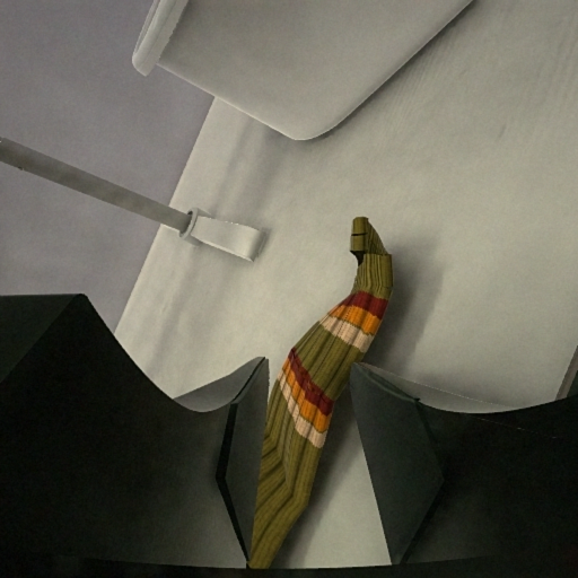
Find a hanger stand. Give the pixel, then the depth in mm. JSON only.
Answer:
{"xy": [244, 245], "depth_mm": 299}

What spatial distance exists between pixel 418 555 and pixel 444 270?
0.114 meters

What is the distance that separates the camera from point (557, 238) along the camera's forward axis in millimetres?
121

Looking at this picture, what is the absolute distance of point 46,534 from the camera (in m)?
0.017

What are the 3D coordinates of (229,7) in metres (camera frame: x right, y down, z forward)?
(-0.033, -0.158, 0.179)

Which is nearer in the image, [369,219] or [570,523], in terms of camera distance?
[570,523]

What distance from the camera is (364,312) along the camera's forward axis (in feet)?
0.480

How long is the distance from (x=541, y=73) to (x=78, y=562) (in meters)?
0.214

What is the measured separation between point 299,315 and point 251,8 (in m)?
0.185

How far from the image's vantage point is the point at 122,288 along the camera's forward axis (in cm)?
68.2

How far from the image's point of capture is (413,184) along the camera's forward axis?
0.184 meters

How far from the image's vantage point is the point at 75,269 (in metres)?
0.629

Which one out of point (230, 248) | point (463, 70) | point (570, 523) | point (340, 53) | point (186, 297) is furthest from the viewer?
point (186, 297)

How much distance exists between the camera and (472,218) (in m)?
0.150

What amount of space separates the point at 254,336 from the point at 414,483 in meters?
0.196

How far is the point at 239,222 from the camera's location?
35.8 cm

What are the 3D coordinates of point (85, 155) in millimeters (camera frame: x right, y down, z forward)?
(-382, -251, 598)

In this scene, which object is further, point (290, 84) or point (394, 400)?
point (290, 84)
